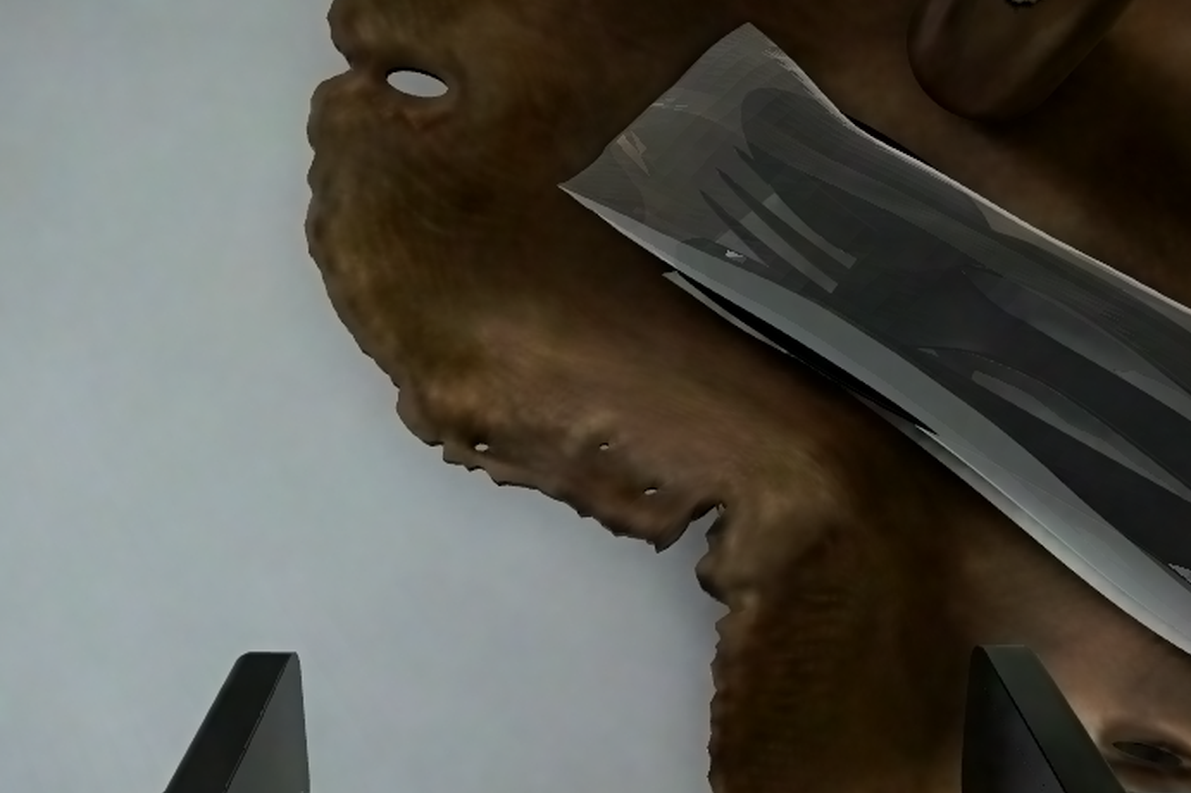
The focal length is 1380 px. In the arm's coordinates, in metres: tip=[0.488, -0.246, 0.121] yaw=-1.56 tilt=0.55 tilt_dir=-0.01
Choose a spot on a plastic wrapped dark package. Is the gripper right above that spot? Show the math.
Plastic wrapped dark package: at (1095, 385)
Where the gripper would land: (618, 715)
Error right in the image ~ 0.076 m
Error up in the image ~ 0.050 m
Image right, in the arm's axes = (cos(yaw), sin(yaw)) = (cos(-1.56), sin(-1.56)) = (0.011, -1.000)
Image up, in the arm's axes = (-sin(yaw), cos(yaw)) = (1.000, 0.011)
Move = error right * image right + error up * image up = 0.076 * (0.011, -1.000) + 0.050 * (1.000, 0.011) = (0.051, -0.075) m
Goal = tip + move = (0.488, -0.246) + (0.051, -0.075) = (0.539, -0.321) m
Distance to move = sqrt(0.051**2 + (-0.075)**2) = 0.091 m
Lined up (within 0.02 m)? 0.091 >= 0.02, so no
